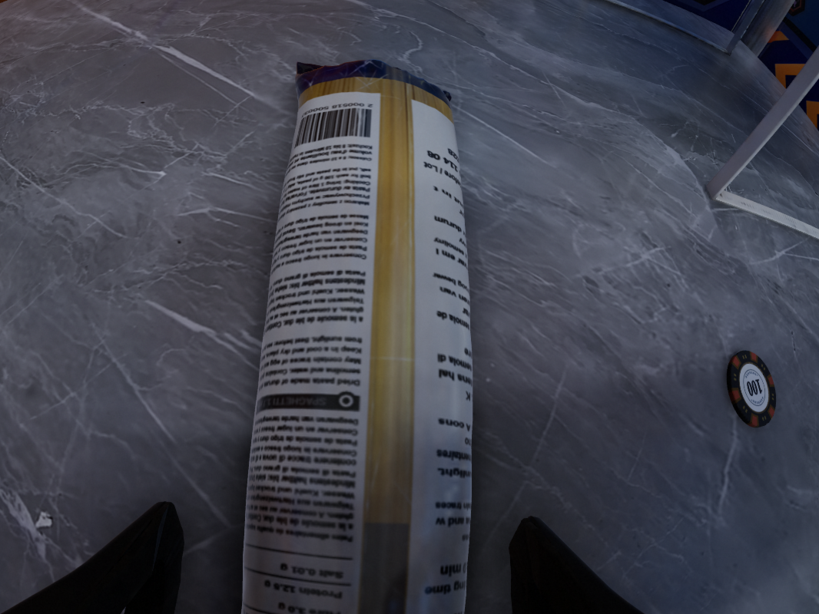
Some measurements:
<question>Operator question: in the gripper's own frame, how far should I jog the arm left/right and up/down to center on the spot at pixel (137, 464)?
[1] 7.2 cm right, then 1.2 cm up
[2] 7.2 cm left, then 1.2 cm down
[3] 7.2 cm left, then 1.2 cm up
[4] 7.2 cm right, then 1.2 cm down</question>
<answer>[2]</answer>
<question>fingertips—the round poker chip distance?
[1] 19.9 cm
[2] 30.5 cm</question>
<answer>[1]</answer>
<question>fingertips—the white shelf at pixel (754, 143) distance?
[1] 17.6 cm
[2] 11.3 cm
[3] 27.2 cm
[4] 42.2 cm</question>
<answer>[3]</answer>
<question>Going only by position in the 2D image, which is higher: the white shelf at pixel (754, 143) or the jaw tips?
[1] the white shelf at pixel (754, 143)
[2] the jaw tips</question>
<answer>[1]</answer>
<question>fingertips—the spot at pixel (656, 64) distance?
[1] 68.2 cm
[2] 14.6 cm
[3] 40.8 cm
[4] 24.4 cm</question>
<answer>[3]</answer>
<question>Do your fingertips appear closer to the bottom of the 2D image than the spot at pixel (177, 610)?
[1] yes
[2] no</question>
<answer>[2]</answer>
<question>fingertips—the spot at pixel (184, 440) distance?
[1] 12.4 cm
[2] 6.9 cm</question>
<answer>[2]</answer>
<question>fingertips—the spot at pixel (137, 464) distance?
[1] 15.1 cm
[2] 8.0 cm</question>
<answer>[2]</answer>
